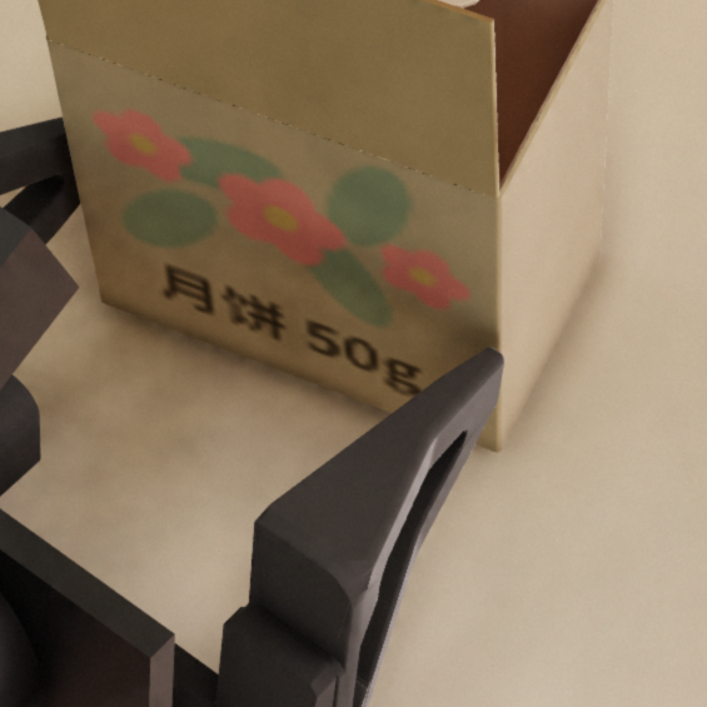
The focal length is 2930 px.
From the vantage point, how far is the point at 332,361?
0.561 m

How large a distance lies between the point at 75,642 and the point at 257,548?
32mm

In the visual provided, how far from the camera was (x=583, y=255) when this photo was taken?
0.570 m

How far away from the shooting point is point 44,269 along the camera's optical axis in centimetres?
41.7

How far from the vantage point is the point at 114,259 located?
22.32 inches

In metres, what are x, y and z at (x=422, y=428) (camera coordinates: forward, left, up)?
(0.494, -0.012, -0.013)

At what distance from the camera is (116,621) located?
453mm

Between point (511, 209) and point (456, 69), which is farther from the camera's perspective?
point (511, 209)

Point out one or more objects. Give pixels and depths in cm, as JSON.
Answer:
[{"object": "small floral box", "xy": [273, 44], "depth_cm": 48.0}]

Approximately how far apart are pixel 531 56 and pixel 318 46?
7.6 cm

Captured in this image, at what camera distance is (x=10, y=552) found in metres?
0.459

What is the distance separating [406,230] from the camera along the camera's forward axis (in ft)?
1.676

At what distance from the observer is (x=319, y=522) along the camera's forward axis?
1.525ft

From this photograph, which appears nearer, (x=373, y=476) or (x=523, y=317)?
(x=373, y=476)

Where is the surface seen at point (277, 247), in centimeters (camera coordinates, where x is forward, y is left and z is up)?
(53.5, 1.4, 1.9)

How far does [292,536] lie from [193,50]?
0.287 feet

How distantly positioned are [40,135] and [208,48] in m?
0.061

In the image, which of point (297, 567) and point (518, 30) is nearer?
point (297, 567)
